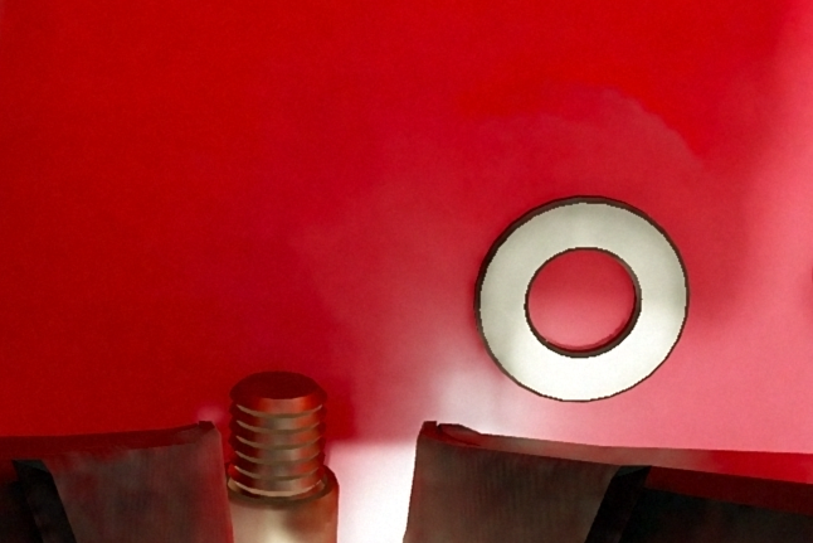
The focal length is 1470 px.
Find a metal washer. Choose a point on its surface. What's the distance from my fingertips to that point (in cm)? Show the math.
Where the fingertips would meet: pixel (310, 516), depth ≈ 10.2 cm
Metal washer: pixel (650, 260), depth ≈ 11.3 cm
Forward = object depth − fingertip depth = 11.3 − 10.2 = 1.1 cm
Right of the fingertips ≈ 2.6 cm
Down from the fingertips ≈ -1.7 cm
Straight-line distance = √(forward² + right² + down²) = √(1.1² + 2.6² + (-1.7)²) = 3.3 cm
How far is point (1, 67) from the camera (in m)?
0.111
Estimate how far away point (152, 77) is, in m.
0.111
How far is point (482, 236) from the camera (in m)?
0.114
